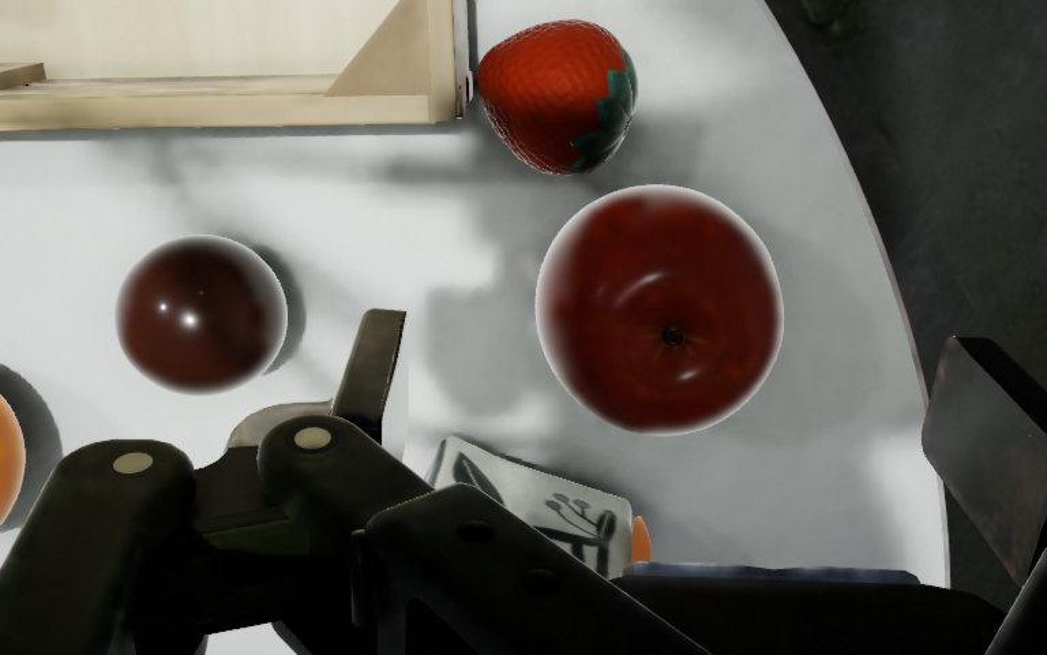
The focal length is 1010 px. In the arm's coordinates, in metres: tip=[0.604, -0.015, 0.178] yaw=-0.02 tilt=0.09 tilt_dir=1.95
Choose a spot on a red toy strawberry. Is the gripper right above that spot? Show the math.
Red toy strawberry: at (550, 111)
Where the gripper would land: (603, 153)
Offset right in the picture ≈ -0.018 m
Offset up in the picture ≈ 0.020 m
Picture right, in the arm's axes = (cos(yaw), sin(yaw)) = (cos(-0.02), sin(-0.02)) = (1.000, -0.020)
Picture up, in the arm's axes = (-sin(yaw), cos(yaw)) = (0.020, 1.000)
Move = offset right · picture right + offset up · picture up = -0.018 · (1.000, -0.020) + 0.020 · (0.020, 1.000) = (-0.018, 0.020) m
New position = tip + move = (0.604, -0.015) + (-0.018, 0.020) = (0.586, 0.005) m
Distance to move = √((-0.018)² + 0.020²) = 0.027 m
Lined up (within 0.02 m)? 0.027 ≥ 0.02, so no
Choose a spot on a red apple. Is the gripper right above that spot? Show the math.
Red apple: at (704, 296)
Where the gripper would land: (603, 153)
Offset right in the picture ≈ 0.025 m
Offset up in the picture ≈ -0.023 m
Picture right, in the arm's axes = (cos(yaw), sin(yaw)) = (cos(-0.02), sin(-0.02)) = (1.000, -0.020)
Picture up, in the arm's axes = (-sin(yaw), cos(yaw)) = (0.020, 1.000)
Move = offset right · picture right + offset up · picture up = 0.025 · (1.000, -0.020) + (-0.023) · (0.020, 1.000) = (0.025, -0.024) m
New position = tip + move = (0.604, -0.015) + (0.025, -0.024) = (0.629, -0.039) m
Distance to move = √(0.025² + (-0.024)²) = 0.035 m
Lined up (within 0.02 m)? 0.035 ≥ 0.02, so no
